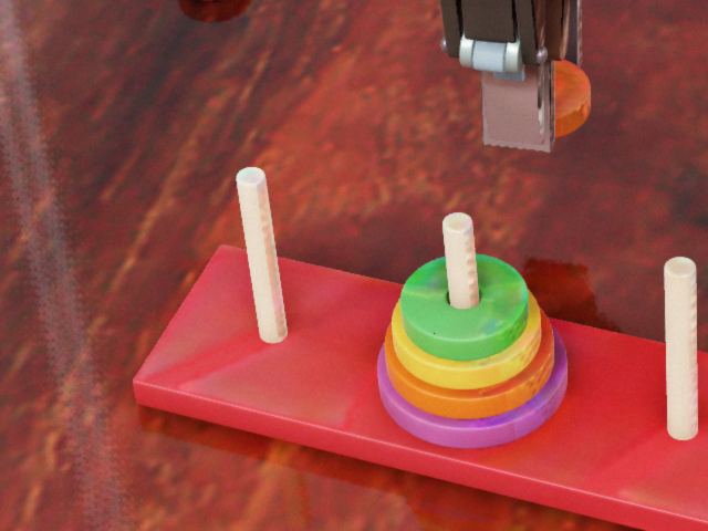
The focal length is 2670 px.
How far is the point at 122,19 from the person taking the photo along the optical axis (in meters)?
0.88

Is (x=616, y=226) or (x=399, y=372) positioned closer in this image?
(x=399, y=372)

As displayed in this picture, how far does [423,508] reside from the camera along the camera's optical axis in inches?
28.08

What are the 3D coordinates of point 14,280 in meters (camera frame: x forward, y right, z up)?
(0.793, -0.101, -0.004)

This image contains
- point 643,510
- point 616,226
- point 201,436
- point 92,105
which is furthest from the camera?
point 92,105

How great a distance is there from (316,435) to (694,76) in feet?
0.63

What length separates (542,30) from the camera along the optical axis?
27.54 inches

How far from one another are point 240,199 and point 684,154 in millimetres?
162

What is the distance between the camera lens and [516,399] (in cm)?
70.9

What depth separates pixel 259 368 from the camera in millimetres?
743

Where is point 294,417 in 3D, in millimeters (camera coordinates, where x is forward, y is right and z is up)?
(728, -16, -41)

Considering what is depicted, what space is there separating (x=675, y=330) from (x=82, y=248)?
0.20 metres

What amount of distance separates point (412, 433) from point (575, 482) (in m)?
0.05

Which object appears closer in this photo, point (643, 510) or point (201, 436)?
point (643, 510)

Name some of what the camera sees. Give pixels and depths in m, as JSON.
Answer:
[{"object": "purple large hanoi block", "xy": [420, 425], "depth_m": 0.713}, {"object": "green block", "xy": [427, 312], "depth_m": 0.706}, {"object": "yellow block", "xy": [444, 372], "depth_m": 0.703}]

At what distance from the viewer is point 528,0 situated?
68.1cm

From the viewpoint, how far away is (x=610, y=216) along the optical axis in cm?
79.3

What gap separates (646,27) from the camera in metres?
0.86
